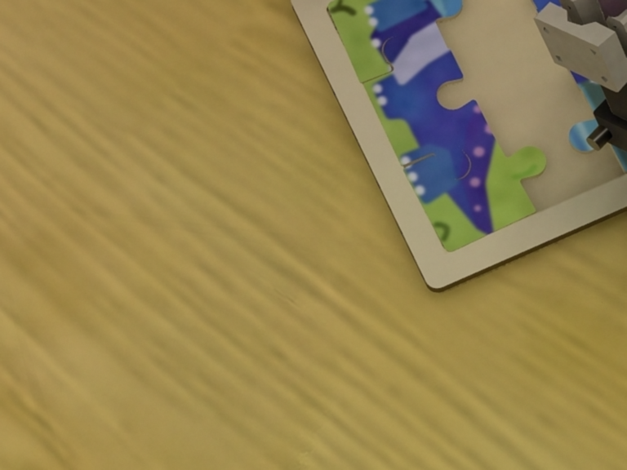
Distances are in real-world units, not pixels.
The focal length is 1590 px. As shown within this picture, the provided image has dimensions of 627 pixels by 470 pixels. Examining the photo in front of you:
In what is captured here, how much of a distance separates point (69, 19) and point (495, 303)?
0.529 ft

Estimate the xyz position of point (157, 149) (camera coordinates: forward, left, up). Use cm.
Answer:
(47.4, 4.6, 2.5)

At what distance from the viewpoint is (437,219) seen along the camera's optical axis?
449 millimetres

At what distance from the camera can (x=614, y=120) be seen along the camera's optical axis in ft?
1.187

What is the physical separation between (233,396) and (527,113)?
0.118m

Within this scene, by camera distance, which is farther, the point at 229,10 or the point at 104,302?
the point at 229,10

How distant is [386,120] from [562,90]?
0.052 metres

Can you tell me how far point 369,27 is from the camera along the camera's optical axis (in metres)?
0.475

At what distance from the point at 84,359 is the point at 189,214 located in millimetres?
52

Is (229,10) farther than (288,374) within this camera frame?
Yes

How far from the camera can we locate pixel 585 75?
34.2 centimetres

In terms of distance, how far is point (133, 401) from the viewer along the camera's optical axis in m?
0.445

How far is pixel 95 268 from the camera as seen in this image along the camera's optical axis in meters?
0.462

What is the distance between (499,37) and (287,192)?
78 millimetres

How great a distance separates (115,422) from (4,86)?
0.114 metres

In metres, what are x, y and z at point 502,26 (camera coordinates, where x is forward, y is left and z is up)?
(0.472, -0.056, 0.062)

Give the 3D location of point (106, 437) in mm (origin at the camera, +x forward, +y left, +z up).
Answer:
(442, 58, -57)

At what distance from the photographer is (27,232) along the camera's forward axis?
18.45 inches

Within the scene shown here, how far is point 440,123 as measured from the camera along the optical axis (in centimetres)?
46.0

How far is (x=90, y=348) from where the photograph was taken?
45.3cm

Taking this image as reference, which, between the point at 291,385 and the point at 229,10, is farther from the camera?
the point at 229,10
